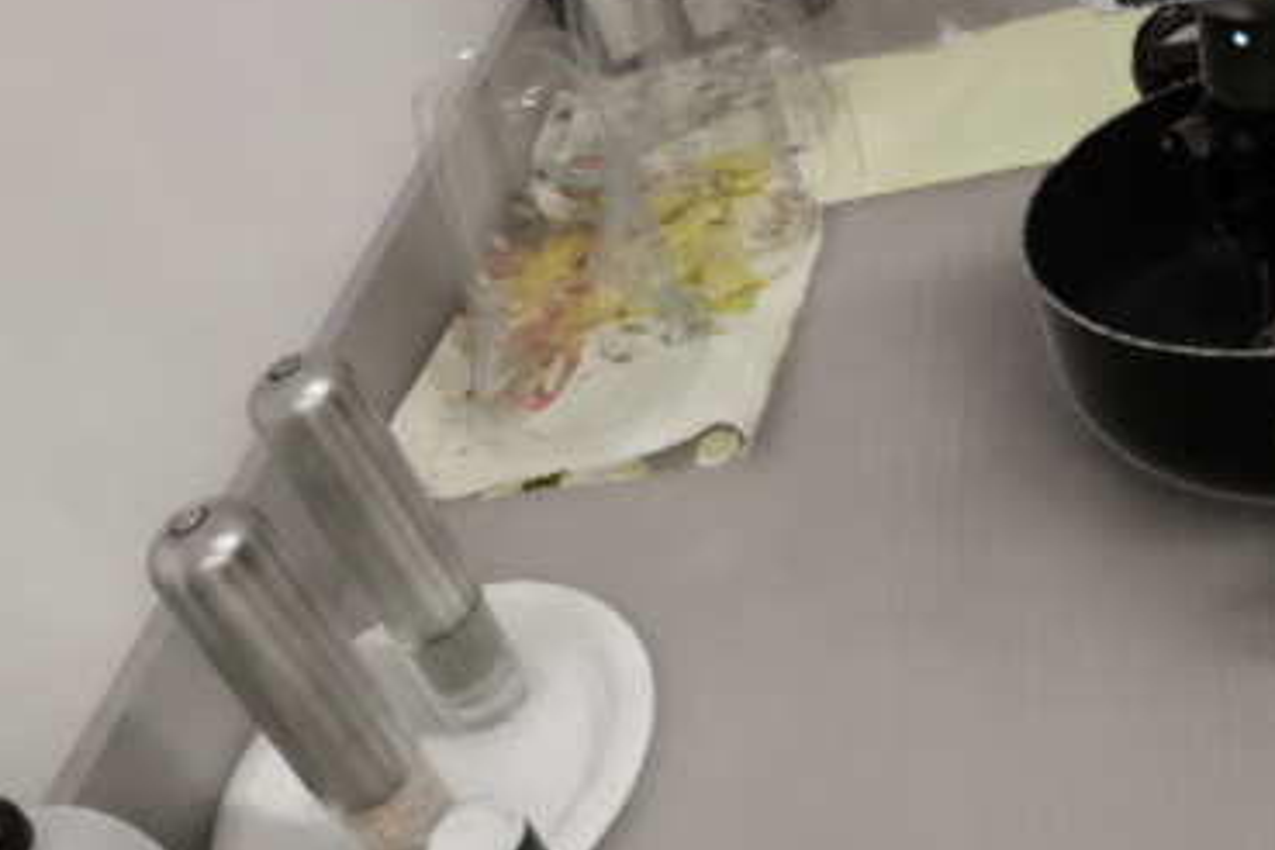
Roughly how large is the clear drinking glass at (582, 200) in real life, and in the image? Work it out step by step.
Actual span ≈ 23.2 cm
Edges: (553, 31), (622, 431)
Span in the image = √((622 − 553)² + (431 − 31)²) = 406 px
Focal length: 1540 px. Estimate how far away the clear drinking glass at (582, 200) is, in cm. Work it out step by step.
Distance from the camera = focal length × actual span / span in the image = 1540 × 23.2 / 406 = 88.0 cm
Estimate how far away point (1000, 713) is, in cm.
65.5
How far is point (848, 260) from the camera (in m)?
0.977
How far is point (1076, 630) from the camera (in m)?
0.676
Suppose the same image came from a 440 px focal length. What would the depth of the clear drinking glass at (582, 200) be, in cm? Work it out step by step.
Distance from the camera = focal length × actual span / span in the image = 440 × 23.2 / 406 = 25.1 cm
